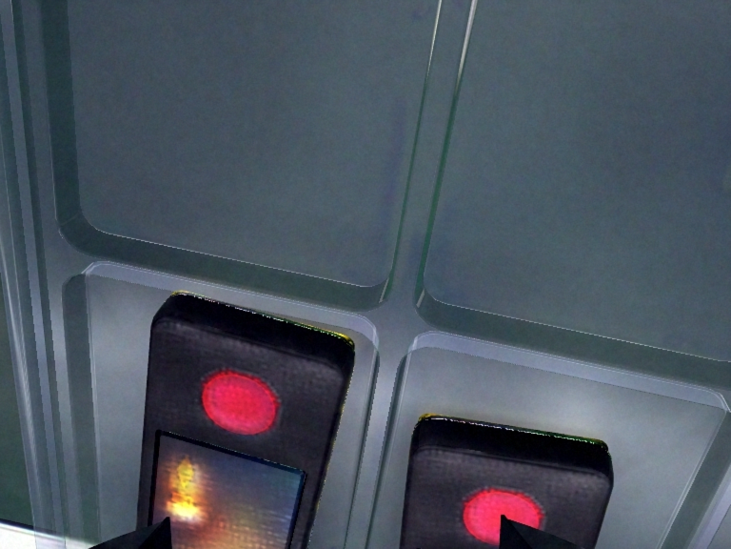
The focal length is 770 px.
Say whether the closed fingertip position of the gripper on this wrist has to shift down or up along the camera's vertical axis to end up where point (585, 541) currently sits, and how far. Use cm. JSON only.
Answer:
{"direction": "down", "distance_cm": 2.7}

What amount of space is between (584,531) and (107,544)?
0.130 m

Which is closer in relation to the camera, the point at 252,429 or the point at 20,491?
the point at 252,429

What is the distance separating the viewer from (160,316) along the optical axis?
0.656ft

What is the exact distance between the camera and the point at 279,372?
0.201 m

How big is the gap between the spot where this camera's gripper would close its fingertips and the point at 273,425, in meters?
0.065

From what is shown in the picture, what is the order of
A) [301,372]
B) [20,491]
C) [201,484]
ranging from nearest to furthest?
[301,372]
[201,484]
[20,491]

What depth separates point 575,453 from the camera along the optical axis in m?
0.203

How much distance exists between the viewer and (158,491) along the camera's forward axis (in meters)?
0.232

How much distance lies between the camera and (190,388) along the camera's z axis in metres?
0.209

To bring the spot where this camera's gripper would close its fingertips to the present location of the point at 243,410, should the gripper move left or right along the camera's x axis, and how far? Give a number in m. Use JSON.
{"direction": "left", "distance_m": 0.028}

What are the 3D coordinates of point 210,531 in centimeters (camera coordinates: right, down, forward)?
(-4.8, 7.9, 23.6)

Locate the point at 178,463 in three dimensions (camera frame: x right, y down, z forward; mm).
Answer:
(-55, 55, 224)

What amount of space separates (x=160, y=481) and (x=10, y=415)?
6.0cm

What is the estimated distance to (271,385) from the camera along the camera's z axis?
20.4 cm

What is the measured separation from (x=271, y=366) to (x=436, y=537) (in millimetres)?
71

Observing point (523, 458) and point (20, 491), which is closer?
point (523, 458)

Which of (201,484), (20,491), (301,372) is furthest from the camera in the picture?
(20,491)

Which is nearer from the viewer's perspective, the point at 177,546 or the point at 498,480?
the point at 498,480

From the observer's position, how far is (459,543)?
220 mm

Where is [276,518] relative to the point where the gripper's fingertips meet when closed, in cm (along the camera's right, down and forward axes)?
(-2.1, 2.7, 8.0)

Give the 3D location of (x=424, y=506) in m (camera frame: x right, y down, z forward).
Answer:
(0.017, 0.065, 0.215)

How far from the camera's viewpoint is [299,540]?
9.11 inches

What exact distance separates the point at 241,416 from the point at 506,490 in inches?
2.95

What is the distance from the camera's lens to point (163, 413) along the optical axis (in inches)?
8.48

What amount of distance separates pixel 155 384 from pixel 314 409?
0.045m

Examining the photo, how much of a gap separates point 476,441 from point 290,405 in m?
0.051
